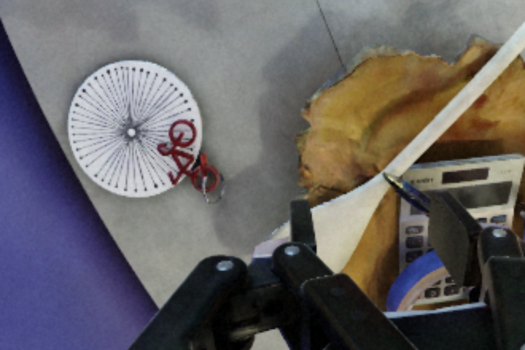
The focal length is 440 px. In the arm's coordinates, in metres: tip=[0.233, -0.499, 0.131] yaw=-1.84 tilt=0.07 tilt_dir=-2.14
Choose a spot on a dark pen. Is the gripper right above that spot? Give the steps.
Dark pen: at (398, 185)
Where the gripper would land: (321, 134)
Gap right in the image ~ 0.045 m
Gap up in the image ~ -0.029 m
Image right, in the arm's axes = (cos(yaw), sin(yaw)) = (cos(-1.84), sin(-1.84)) = (-0.266, -0.964)
Image up, in the arm's axes = (-sin(yaw), cos(yaw)) = (0.964, -0.266)
Move = gap right * image right + gap up * image up = 0.045 * (-0.266, -0.964) + (-0.029) * (0.964, -0.266) = (-0.040, -0.036) m
New position = tip + move = (0.233, -0.499) + (-0.040, -0.036) = (0.193, -0.535) m
Distance to move = sqrt((-0.040)**2 + (-0.036)**2) = 0.054 m
Lined up (within 0.02 m)? 0.054 >= 0.02, so no
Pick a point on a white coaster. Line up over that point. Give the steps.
White coaster: at (110, 107)
Where the gripper would land: (321, 134)
Gap right in the image ~ -0.147 m
Gap up in the image ~ 0.023 m
Image right, in the arm's axes = (cos(yaw), sin(yaw)) = (cos(-1.84), sin(-1.84)) = (-0.266, -0.964)
Image up, in the arm's axes = (-sin(yaw), cos(yaw)) = (0.964, -0.266)
Move = gap right * image right + gap up * image up = -0.147 * (-0.266, -0.964) + 0.023 * (0.964, -0.266) = (0.061, 0.136) m
New position = tip + move = (0.233, -0.499) + (0.061, 0.136) = (0.294, -0.363) m
Distance to move = sqrt(0.061**2 + 0.136**2) = 0.149 m
Lined up already (within 0.02 m)? 0.149 >= 0.02, so no
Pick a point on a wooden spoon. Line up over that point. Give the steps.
Wooden spoon: at (355, 210)
Where the gripper would land: (321, 134)
Gap right in the image ~ 0.020 m
Gap up in the image ~ -0.049 m
Image right, in the arm's axes = (cos(yaw), sin(yaw)) = (cos(-1.84), sin(-1.84)) = (-0.266, -0.964)
Image up, in the arm's axes = (-sin(yaw), cos(yaw)) = (0.964, -0.266)
Move = gap right * image right + gap up * image up = 0.020 * (-0.266, -0.964) + (-0.049) * (0.964, -0.266) = (-0.053, -0.006) m
New position = tip + move = (0.233, -0.499) + (-0.053, -0.006) = (0.180, -0.505) m
Distance to move = sqrt((-0.053)**2 + (-0.006)**2) = 0.053 m
Lined up already (within 0.02 m)? 0.053 >= 0.02, so no
